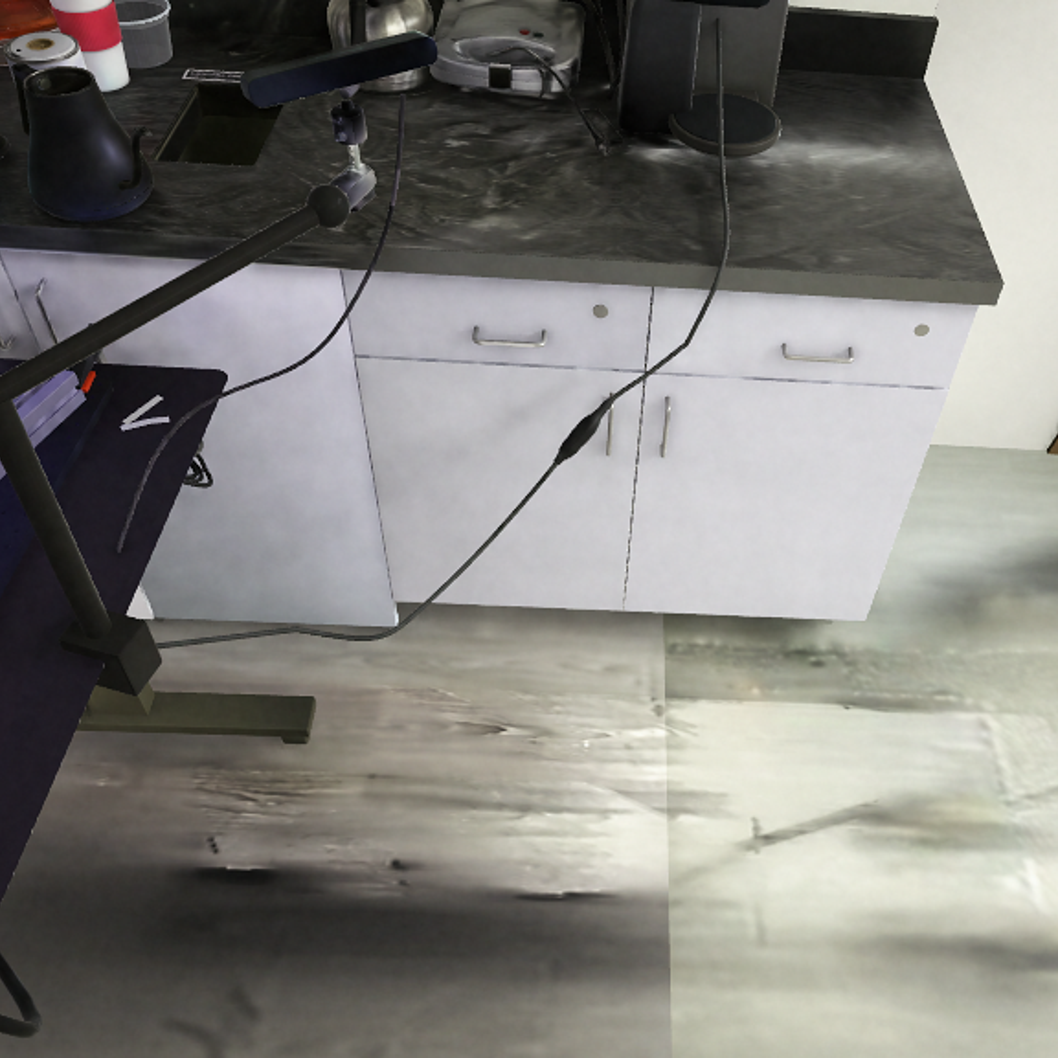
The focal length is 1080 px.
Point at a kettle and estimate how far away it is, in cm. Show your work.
Position in the image: (74, 133)
Endpoints: (76, 66), (98, 220)
Apparent size = √((98 - 76)² + (220 - 66)²) = 156 px
Real size ≈ 18.7 cm
Depth = focal length × real size / apparent size = 1080 × 18.7 / 156 = 129.5 cm
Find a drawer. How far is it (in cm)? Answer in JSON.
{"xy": [621, 342], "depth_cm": 154.1}
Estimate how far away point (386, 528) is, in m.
1.824
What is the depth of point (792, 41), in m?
1.812
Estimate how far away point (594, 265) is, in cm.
142.9
